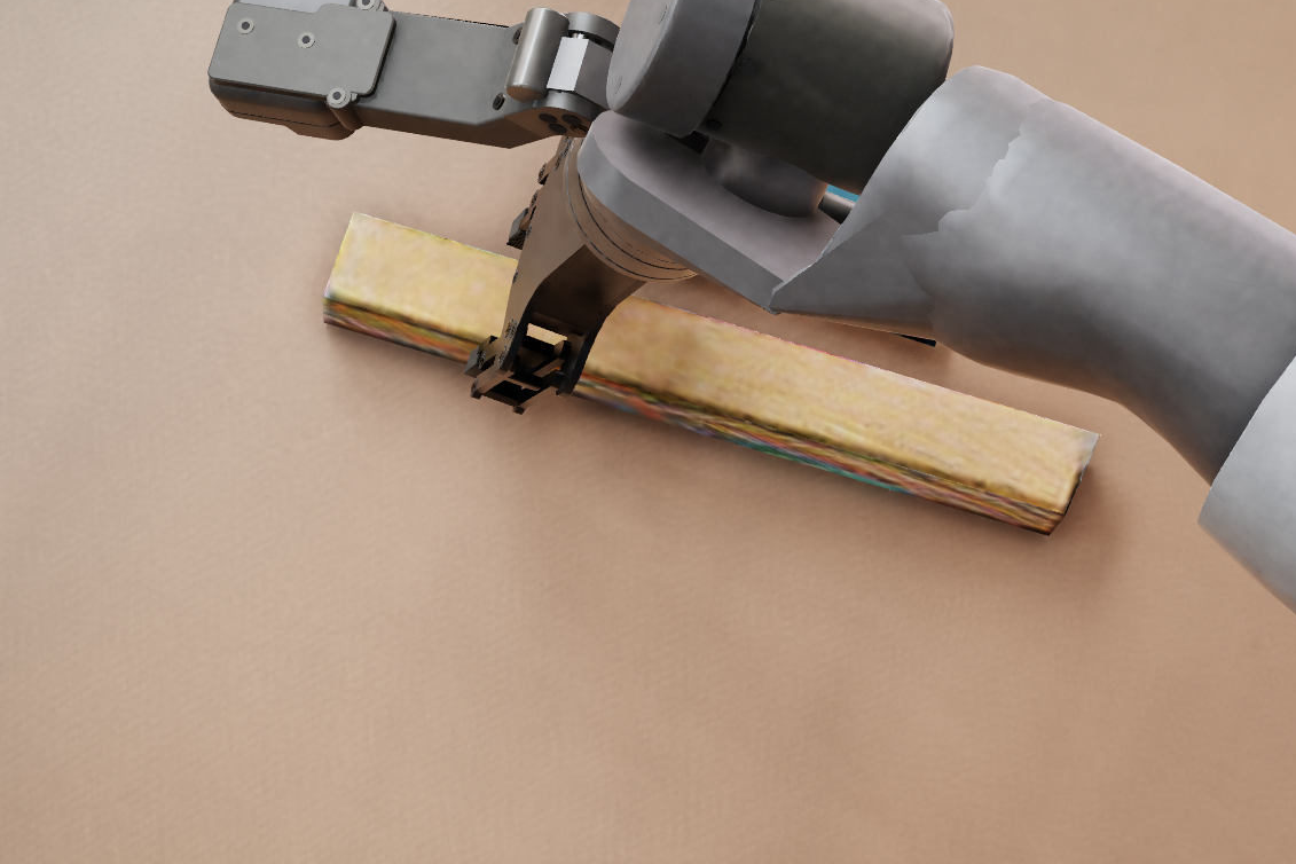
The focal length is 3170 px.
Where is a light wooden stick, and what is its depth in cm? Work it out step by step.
Location: (864, 401)
Edges: (820, 468), (852, 359)
Apparent span = √((852 - 820)² + (468 - 359)²) = 114 px
True span ≈ 4.1 cm
Depth = focal length × true span / apparent span = 3170 × 4.1 / 114 = 114.0 cm
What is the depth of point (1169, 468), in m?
1.111
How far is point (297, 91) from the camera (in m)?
0.916
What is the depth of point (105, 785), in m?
1.042
